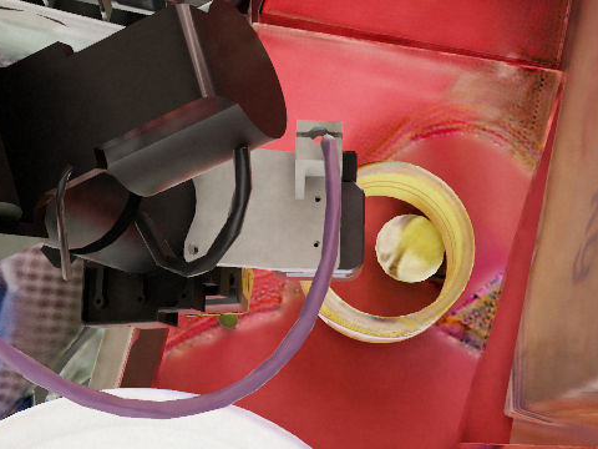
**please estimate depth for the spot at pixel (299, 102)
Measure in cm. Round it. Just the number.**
71

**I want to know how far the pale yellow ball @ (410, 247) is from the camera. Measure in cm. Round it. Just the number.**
66

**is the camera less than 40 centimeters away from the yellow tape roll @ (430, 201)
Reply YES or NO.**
NO

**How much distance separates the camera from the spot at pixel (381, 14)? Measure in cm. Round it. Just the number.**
73

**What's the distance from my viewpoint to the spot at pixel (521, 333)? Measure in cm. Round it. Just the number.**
68

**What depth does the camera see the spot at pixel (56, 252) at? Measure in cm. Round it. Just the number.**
54

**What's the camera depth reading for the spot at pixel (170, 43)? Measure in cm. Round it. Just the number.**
43

